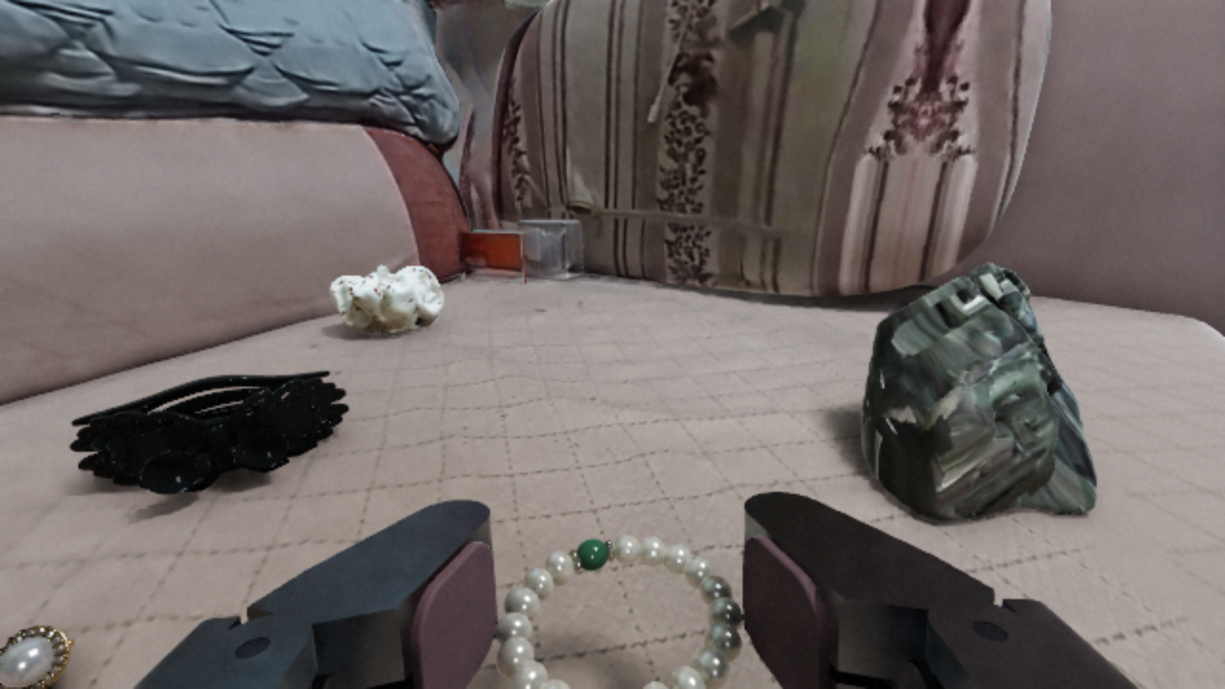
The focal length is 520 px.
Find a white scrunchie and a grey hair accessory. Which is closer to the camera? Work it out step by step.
White scrunchie: at (368, 307), depth ~ 42.6 cm
Grey hair accessory: at (933, 404), depth ~ 24.6 cm
Comparison: 24.6 < 42.6
Answer: grey hair accessory
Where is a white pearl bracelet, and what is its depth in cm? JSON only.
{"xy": [512, 628], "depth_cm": 13.5}
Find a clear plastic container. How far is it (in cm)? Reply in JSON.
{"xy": [557, 253], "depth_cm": 62.3}
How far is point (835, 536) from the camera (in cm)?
11.9
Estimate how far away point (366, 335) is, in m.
0.447
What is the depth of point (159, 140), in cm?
45.6
